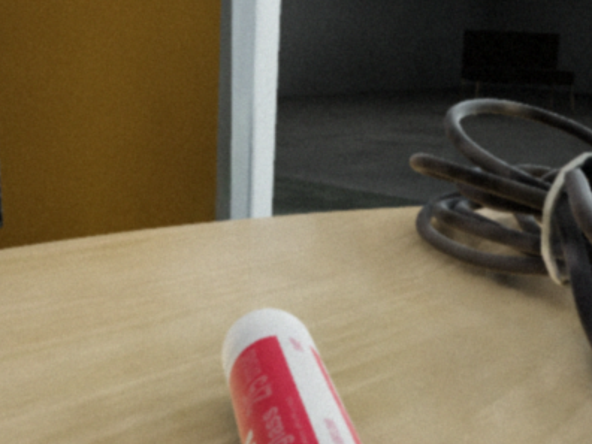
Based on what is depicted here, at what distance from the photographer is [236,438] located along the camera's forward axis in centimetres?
17.2

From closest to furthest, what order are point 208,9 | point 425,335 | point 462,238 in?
point 425,335
point 462,238
point 208,9

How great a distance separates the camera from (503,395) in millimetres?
198

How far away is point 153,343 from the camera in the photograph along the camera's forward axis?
0.731 ft

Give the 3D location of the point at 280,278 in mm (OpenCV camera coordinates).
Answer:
(-5, 17, 285)

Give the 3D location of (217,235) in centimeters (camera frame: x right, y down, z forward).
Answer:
(-2.8, 0.5, 34.2)

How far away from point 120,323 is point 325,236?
0.408 feet

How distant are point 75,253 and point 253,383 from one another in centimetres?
16.5

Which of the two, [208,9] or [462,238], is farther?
[208,9]

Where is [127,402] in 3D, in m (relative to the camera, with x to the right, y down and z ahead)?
(-0.033, 0.035, 0.187)

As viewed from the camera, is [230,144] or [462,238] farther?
[230,144]

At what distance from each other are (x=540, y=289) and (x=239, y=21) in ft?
5.628

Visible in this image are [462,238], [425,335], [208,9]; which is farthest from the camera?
[208,9]

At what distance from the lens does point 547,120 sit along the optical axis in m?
0.406

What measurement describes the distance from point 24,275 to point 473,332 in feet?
0.426

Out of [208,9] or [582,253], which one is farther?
[208,9]

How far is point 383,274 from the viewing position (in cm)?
29.5

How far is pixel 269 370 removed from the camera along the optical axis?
15.7cm

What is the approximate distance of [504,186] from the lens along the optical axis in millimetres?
281

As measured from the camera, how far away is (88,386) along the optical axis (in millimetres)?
195

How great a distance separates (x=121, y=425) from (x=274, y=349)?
0.112ft

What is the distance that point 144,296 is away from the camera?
0.261 meters

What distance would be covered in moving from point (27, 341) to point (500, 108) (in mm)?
245
